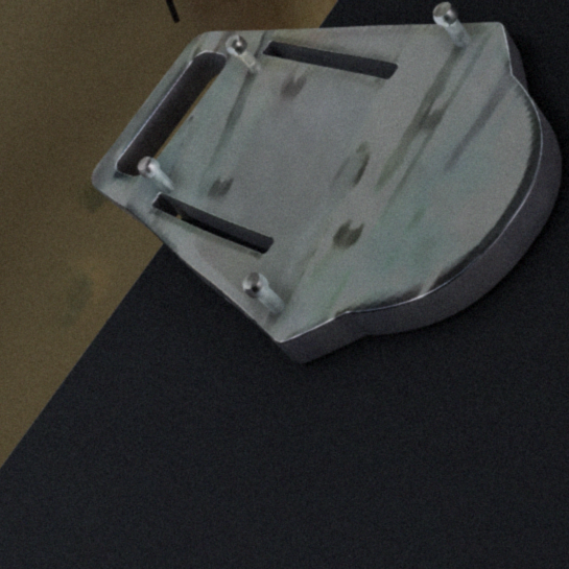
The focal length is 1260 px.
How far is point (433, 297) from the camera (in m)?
0.542
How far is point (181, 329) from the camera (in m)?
0.655
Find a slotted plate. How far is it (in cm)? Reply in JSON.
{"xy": [411, 122], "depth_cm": 60.3}
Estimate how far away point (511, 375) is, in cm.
52.0
